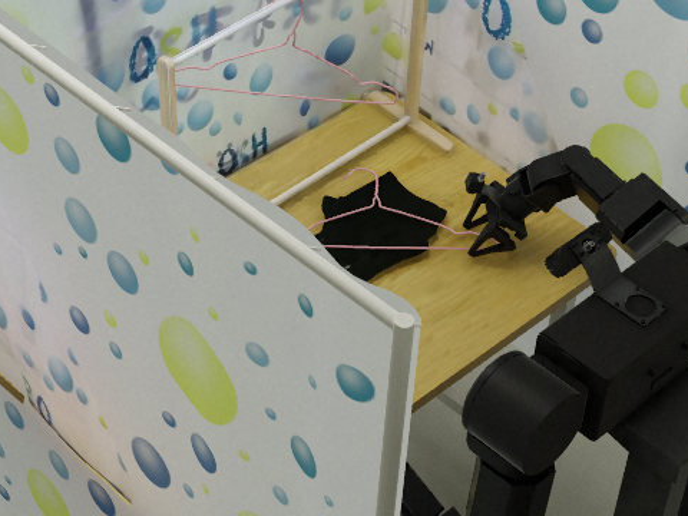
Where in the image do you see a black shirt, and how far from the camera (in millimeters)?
(336, 231), 3013 millimeters

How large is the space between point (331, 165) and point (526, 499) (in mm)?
1080

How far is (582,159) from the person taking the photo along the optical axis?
2.893 m

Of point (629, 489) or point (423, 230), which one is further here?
point (423, 230)

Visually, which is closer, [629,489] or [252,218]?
[252,218]

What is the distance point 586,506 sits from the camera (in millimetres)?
3577

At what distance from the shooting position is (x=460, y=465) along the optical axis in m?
3.641

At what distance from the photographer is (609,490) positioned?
142.12 inches

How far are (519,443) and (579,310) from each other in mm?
213

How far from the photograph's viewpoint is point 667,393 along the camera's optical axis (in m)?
2.285

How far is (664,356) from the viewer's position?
2.236 meters

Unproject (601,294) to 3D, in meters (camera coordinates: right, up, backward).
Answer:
(0.329, -0.047, -2.243)

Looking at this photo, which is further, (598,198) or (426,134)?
(426,134)

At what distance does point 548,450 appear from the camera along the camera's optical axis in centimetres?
216.1

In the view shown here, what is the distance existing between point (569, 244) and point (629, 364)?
18.0 centimetres

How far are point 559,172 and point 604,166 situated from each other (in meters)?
0.081

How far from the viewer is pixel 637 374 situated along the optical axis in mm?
2201

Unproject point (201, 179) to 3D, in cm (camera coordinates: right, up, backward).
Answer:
(-15.6, 8.5, -190.9)
